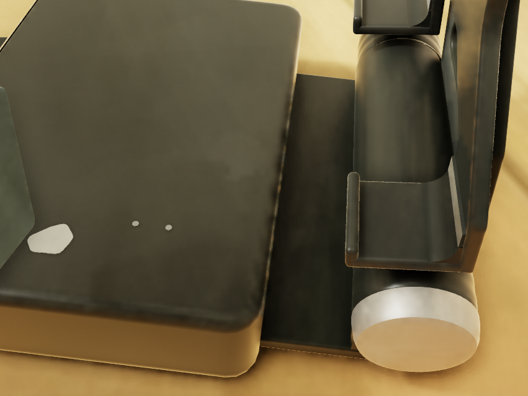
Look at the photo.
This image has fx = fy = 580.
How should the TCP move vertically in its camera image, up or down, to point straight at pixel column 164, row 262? Down.
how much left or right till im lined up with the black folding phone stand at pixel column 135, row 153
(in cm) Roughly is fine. 3 cm to the left.
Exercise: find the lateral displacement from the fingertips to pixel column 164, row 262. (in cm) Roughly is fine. 2 cm to the left.
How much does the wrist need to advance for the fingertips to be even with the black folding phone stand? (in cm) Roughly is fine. 3 cm.
